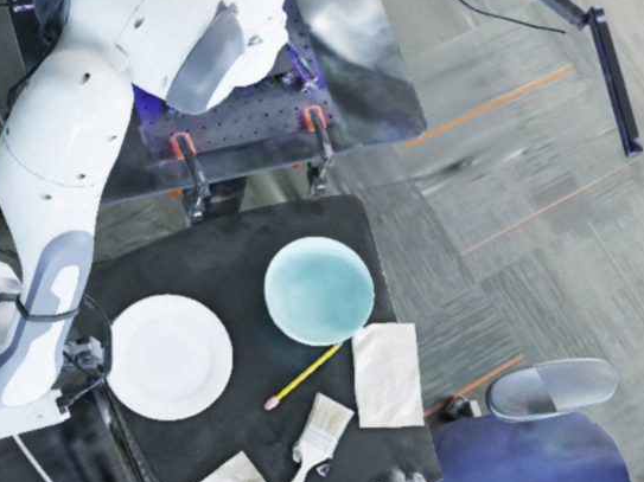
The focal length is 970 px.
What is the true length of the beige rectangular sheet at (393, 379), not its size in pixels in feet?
0.5 ft
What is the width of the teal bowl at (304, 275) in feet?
0.5 ft
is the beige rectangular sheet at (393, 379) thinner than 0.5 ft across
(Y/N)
Y
